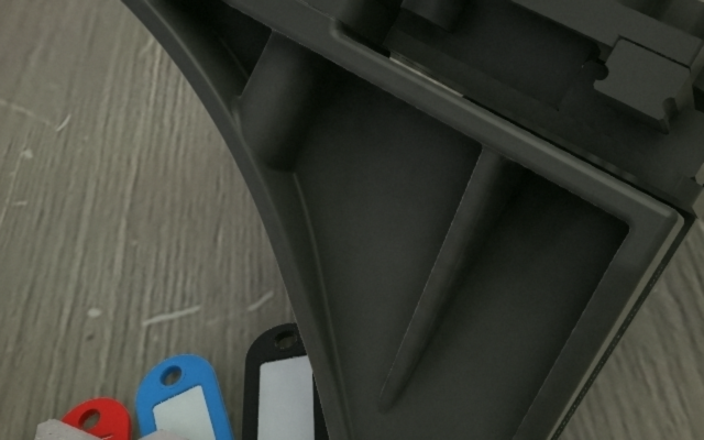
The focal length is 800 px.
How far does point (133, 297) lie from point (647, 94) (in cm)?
18.0

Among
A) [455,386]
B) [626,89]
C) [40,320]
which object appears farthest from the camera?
[40,320]

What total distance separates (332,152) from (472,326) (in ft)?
0.12

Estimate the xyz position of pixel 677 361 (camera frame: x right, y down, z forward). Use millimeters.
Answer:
(79, 34, 193)

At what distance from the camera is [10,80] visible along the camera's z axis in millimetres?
326

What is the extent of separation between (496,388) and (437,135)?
0.04 meters

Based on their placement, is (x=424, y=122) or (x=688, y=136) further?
(x=424, y=122)

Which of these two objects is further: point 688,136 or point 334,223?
point 334,223

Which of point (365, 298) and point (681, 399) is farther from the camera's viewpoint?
point (681, 399)

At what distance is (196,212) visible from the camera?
0.26 meters

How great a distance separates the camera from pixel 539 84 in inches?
4.41

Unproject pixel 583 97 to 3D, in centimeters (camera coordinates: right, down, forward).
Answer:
(3.1, -1.7, 10.8)

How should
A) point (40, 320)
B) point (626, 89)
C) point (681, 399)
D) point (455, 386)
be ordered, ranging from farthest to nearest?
1. point (40, 320)
2. point (681, 399)
3. point (455, 386)
4. point (626, 89)

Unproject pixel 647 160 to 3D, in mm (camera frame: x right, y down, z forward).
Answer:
(39, -8, 104)

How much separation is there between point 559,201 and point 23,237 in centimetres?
20.3

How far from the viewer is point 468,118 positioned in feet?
0.34

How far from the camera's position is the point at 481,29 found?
11.6cm

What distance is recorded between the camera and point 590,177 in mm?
97

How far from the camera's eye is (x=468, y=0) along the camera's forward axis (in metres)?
0.12

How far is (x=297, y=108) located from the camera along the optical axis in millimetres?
126

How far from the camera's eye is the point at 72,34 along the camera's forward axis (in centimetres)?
34.1

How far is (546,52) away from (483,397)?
0.170ft

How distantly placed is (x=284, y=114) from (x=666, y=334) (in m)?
0.12
